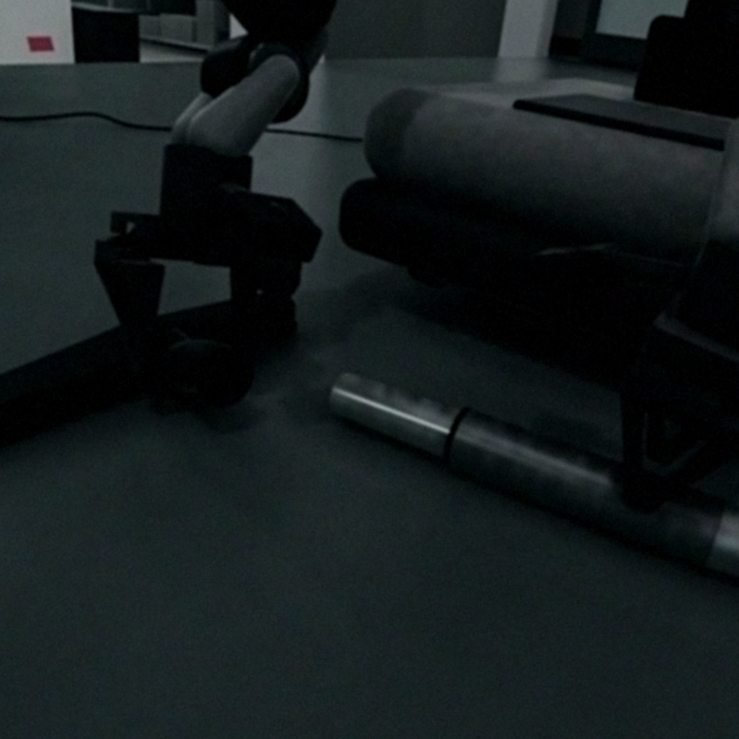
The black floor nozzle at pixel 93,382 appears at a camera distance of 49 centimeters.
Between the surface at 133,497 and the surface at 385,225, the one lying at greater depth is the surface at 385,225.
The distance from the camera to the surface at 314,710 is 32 centimeters.
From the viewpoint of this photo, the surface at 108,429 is 49 centimeters away.
